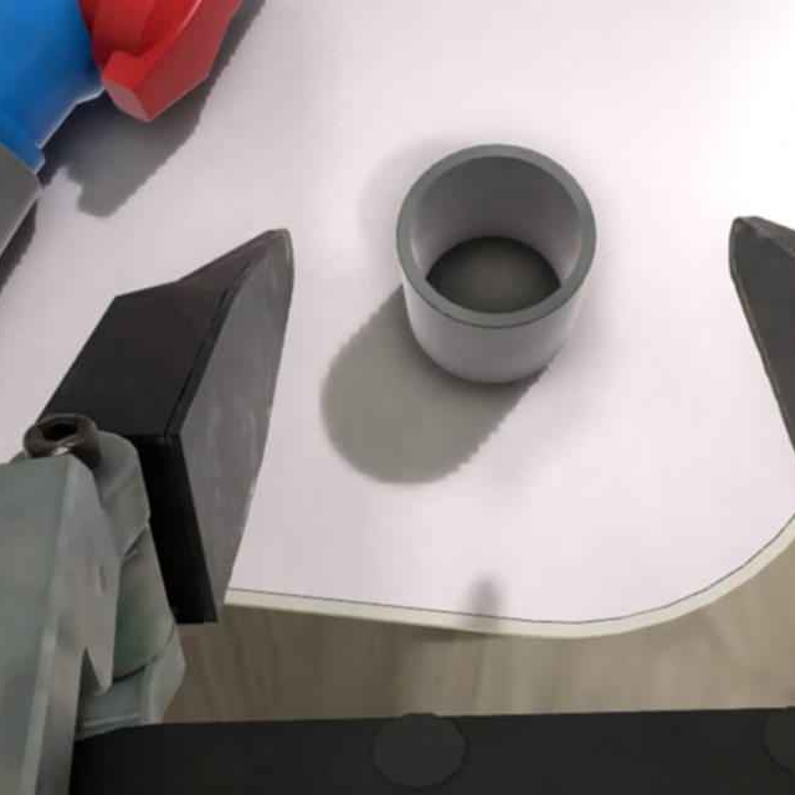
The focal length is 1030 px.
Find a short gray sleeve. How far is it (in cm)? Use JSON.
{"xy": [451, 186], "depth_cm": 17.9}
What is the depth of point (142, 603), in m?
0.078
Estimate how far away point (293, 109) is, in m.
0.215
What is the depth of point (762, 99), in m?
0.210
